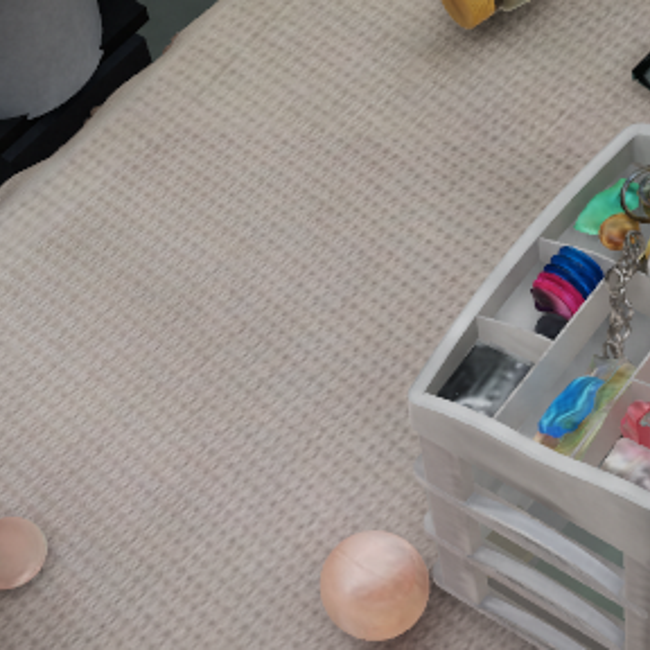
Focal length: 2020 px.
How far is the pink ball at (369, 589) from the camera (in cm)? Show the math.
Physical size ≈ 6.1 cm
Endpoints: (336, 623), (412, 547)
Apparent size = √((412 − 336)² + (623 − 547)²) = 107 px
Distance = focal length × physical size / apparent size = 2020 × 6.1 / 107 = 115.2 cm
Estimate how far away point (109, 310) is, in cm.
133.3
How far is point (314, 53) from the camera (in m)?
1.437
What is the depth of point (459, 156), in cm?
136.8
